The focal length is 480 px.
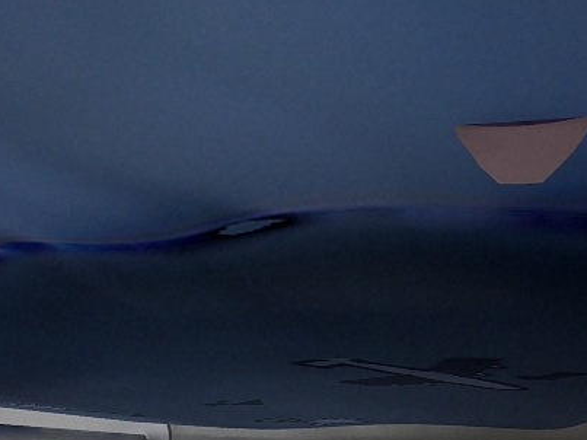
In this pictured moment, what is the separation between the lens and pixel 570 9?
0.216 ft

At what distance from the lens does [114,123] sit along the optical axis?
9.5cm

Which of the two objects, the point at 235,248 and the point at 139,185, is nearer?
the point at 139,185

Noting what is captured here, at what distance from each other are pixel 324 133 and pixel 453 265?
65mm

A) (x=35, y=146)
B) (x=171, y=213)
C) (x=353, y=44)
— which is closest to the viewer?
(x=353, y=44)

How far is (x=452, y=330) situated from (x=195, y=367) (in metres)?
0.164

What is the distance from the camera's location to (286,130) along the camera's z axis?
0.317 ft

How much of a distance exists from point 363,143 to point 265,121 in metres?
0.020

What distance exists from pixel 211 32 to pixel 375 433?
0.797 m

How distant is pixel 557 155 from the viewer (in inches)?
3.53

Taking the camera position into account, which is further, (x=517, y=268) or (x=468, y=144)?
(x=517, y=268)

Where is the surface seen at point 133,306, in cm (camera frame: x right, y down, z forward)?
(-6.9, 3.7, 19.8)

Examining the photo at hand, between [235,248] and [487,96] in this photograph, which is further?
[235,248]

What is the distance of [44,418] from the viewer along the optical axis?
3.223ft

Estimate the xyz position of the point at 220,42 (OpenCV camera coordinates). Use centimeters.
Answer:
(-1.2, -2.9, 8.0)

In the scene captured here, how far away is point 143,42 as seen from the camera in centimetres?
8.1

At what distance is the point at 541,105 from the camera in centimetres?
8.1

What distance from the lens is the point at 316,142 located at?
0.323 feet

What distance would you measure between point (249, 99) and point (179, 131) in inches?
0.67

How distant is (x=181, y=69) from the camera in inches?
3.35

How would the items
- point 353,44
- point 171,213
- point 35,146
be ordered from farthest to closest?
1. point 171,213
2. point 35,146
3. point 353,44

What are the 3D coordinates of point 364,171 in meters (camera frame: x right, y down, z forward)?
(0.015, -0.010, 0.105)

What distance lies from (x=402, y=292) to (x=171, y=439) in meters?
0.853
